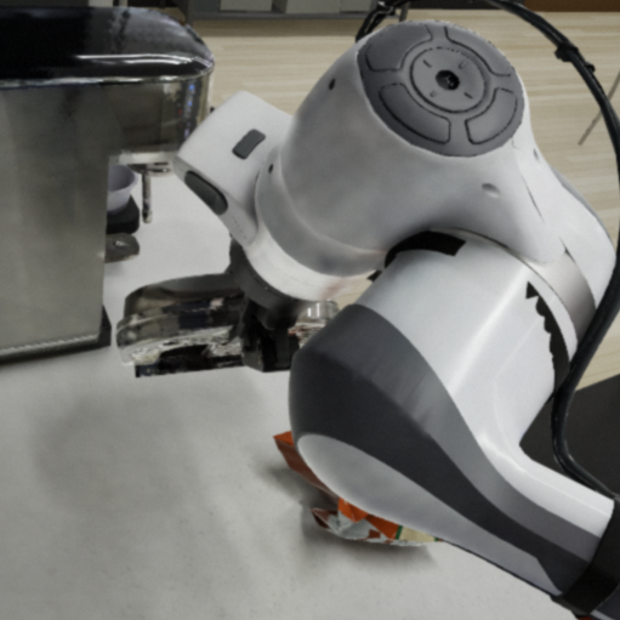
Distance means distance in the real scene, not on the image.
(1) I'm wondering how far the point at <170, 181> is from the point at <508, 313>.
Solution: About 85.3cm
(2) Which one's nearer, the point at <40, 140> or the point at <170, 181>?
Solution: The point at <40, 140>
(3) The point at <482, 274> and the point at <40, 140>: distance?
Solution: About 45.5cm
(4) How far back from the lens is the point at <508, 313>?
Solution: About 33.9cm
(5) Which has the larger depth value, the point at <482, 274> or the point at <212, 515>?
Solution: The point at <212, 515>
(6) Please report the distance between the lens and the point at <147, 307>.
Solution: About 62.0cm
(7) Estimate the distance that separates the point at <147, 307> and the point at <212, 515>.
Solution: About 20.1cm
